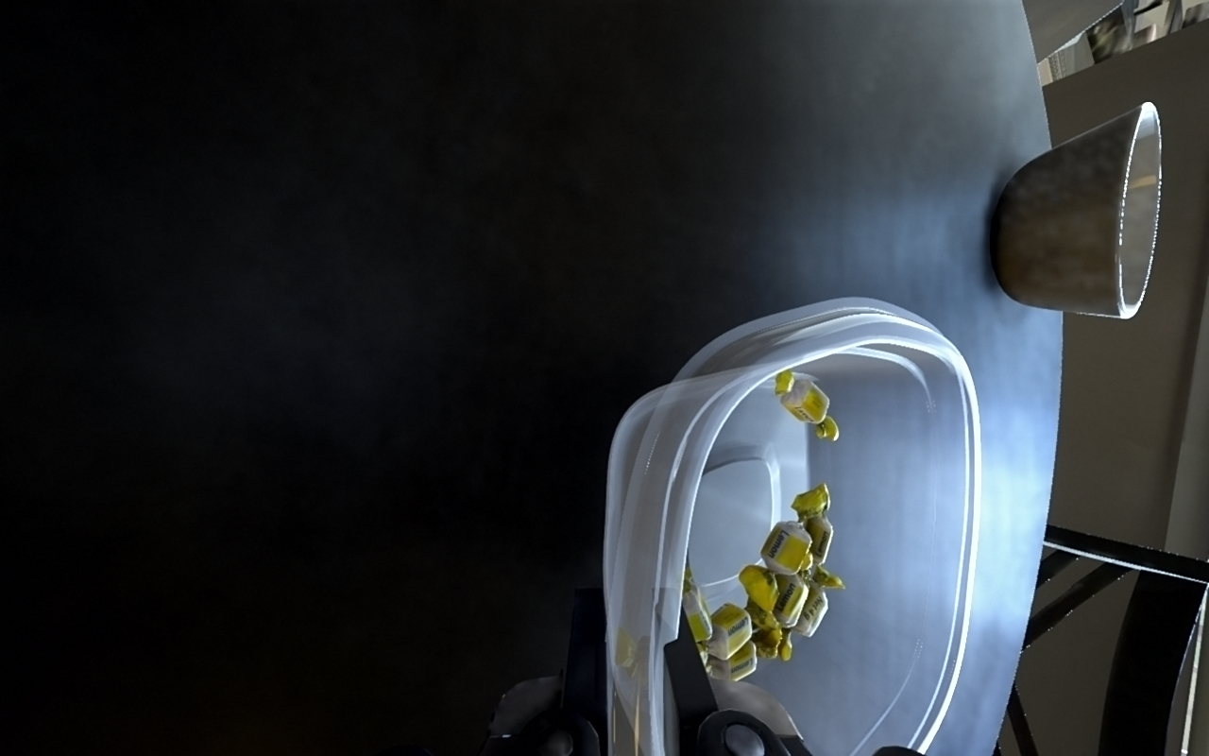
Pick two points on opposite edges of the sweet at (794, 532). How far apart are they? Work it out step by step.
Physical span ≈ 5.9 cm
Edges: (751, 598), (821, 491)
Apparent span = √((821 − 751)² + (598 − 491)²) = 128 px
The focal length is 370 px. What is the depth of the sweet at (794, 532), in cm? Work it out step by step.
Distance = focal length × physical span ÷ apparent span = 370 × 5.9 ÷ 128 = 17.1 cm
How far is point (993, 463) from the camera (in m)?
0.393
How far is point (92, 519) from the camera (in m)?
0.088
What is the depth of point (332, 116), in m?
0.104
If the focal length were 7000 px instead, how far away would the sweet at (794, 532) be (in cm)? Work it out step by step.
Distance = focal length × physical span ÷ apparent span = 7000 × 5.9 ÷ 128 = 322.7 cm
